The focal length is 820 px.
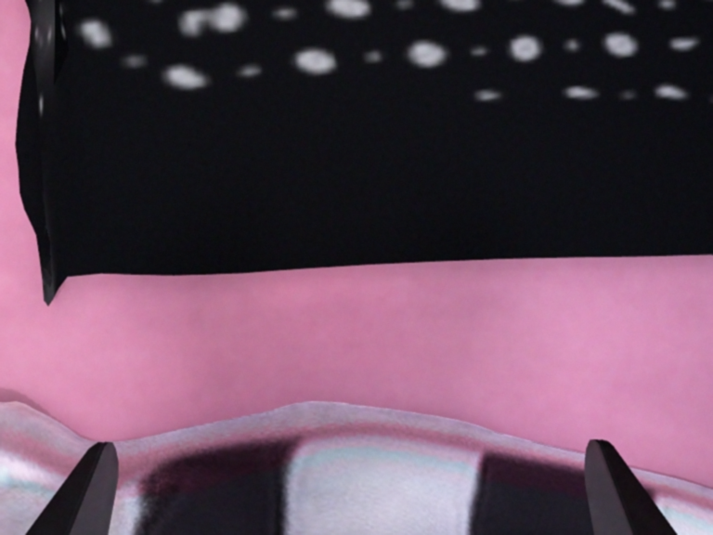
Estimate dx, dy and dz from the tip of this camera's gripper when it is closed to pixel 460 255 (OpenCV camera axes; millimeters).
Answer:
(29, -23, 131)

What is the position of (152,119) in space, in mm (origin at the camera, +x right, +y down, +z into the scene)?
(-56, -40, 223)

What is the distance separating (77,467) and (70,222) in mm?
150

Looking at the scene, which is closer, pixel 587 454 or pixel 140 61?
pixel 587 454

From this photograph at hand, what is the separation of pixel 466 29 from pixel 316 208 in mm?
64

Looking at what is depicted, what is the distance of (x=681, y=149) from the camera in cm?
22.3

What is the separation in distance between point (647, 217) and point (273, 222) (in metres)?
0.102

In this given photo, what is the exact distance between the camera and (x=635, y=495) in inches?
3.23

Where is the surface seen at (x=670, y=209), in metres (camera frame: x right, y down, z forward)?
(0.086, -0.016, 0.224)

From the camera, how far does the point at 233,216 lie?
22.4cm

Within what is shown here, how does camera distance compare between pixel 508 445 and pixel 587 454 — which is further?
pixel 508 445

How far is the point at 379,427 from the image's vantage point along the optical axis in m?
0.227

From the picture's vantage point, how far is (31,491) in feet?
0.705

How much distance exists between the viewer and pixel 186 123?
22.3cm

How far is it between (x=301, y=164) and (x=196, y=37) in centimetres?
4.5

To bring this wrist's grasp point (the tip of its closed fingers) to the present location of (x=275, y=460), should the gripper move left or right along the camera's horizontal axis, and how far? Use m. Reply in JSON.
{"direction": "left", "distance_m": 0.022}

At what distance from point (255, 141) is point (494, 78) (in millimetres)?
67

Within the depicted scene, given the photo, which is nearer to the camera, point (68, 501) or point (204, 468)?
point (68, 501)

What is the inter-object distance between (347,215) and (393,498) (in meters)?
0.077

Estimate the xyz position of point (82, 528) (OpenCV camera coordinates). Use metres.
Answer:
(-0.027, 0.026, 0.081)

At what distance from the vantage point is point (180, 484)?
8.58 inches

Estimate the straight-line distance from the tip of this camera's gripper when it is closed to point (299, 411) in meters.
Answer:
0.136

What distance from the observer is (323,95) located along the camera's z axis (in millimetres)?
223

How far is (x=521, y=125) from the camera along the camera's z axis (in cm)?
22.3

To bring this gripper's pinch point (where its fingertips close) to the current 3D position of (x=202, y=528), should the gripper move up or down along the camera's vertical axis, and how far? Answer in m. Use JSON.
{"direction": "down", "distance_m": 0.048}
